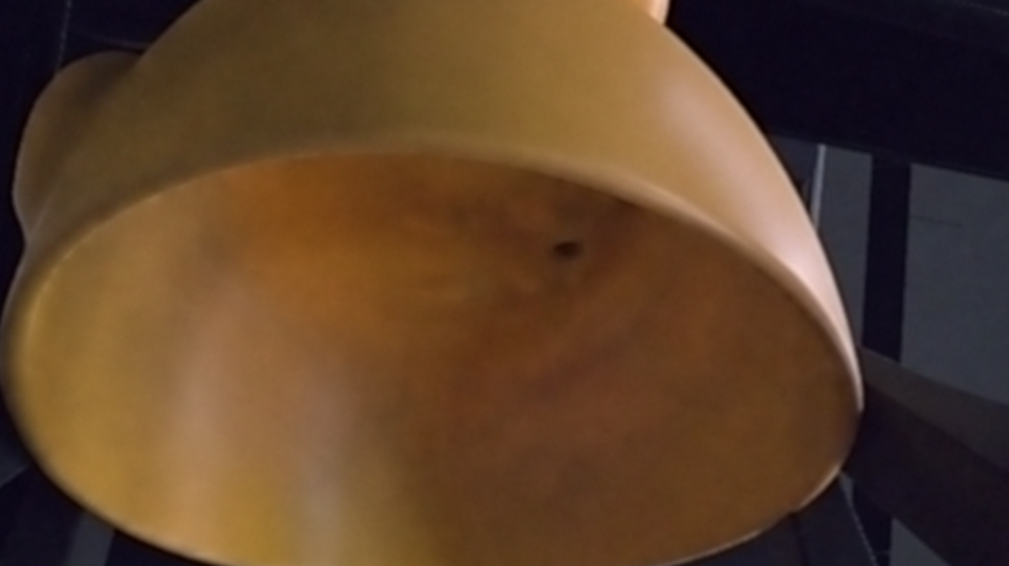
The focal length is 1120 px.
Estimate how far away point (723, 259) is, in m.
0.120
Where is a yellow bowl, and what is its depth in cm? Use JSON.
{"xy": [338, 250], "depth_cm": 13.6}
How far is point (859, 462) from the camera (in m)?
0.098
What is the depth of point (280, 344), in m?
0.151
